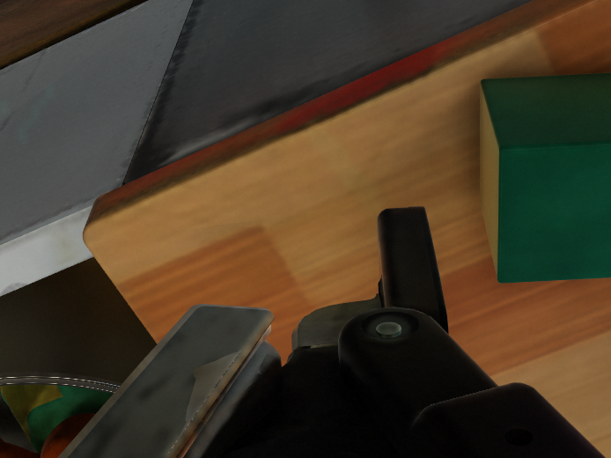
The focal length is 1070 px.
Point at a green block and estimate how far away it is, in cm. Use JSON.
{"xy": [540, 163], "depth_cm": 18.9}
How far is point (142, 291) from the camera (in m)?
0.236
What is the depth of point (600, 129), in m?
0.192
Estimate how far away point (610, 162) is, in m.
0.189
